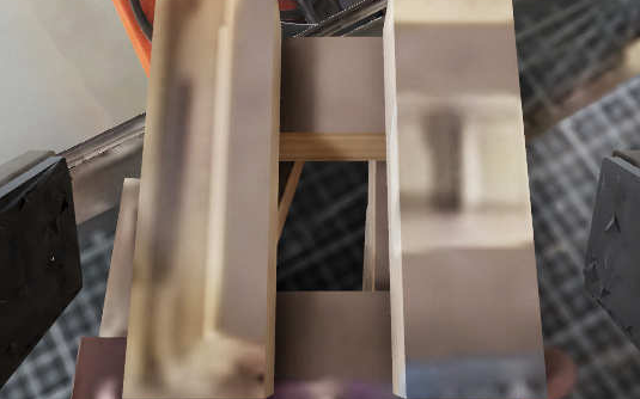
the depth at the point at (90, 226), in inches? It's roughly 6.5 in from the lens.
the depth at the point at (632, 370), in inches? It's roughly 6.1 in from the lens.
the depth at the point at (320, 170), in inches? It's roughly 6.7 in from the lens.
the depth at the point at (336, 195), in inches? It's roughly 6.6 in from the lens.
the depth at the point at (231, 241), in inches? It's roughly 3.7 in from the lens.
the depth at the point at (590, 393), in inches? It's roughly 6.0 in from the lens.
